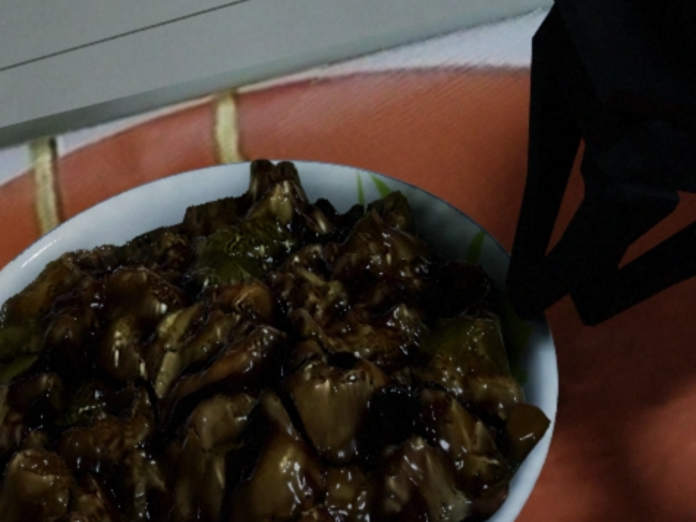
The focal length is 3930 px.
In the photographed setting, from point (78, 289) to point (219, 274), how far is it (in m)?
0.040

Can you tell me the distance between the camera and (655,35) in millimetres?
1013

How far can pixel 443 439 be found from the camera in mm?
1051

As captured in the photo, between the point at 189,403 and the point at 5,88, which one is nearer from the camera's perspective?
the point at 189,403

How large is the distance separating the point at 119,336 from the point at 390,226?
83 millimetres

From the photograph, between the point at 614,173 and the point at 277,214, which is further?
the point at 277,214

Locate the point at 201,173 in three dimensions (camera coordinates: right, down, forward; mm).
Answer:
(-42, -25, 1137)

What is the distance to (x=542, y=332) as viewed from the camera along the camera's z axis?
1.078 metres

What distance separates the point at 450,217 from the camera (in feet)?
3.645

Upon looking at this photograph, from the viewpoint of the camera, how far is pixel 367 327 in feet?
3.540

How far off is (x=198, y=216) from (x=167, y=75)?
87.3 cm

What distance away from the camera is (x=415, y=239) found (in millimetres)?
1106

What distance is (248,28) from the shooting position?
2.018 metres

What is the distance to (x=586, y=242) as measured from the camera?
1.033 m

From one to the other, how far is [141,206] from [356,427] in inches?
4.88

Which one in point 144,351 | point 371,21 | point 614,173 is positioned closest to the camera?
point 614,173

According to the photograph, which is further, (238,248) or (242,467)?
(238,248)

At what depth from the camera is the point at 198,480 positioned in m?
1.052

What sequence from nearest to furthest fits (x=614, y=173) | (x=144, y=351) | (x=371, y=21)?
(x=614, y=173)
(x=144, y=351)
(x=371, y=21)

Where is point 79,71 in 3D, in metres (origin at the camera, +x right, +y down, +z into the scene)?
(-0.137, -0.097, 2.018)

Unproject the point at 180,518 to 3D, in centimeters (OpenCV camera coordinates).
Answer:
(-4.5, 6.9, 105.4)

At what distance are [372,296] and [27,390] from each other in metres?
0.099

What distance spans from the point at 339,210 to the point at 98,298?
76 mm
